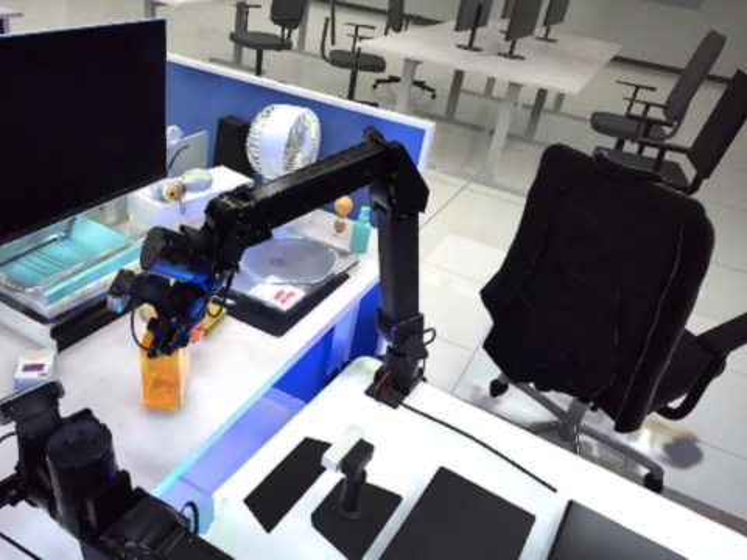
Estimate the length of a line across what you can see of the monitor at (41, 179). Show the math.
Actual size ≈ 41.4 cm
Edge pixels: (26, 31), (53, 285)
Apparent size = √((53 − 26)² + (285 − 31)²) = 255 px
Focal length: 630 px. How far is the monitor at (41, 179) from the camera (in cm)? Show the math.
Depth = focal length × actual size ÷ apparent size = 630 × 41.4 ÷ 255 = 102.3 cm
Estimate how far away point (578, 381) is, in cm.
160.8
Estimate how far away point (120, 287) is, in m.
0.858
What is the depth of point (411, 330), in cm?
103.4
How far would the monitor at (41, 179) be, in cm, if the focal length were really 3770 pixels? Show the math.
Depth = focal length × actual size ÷ apparent size = 3770 × 41.4 ÷ 255 = 612.1 cm
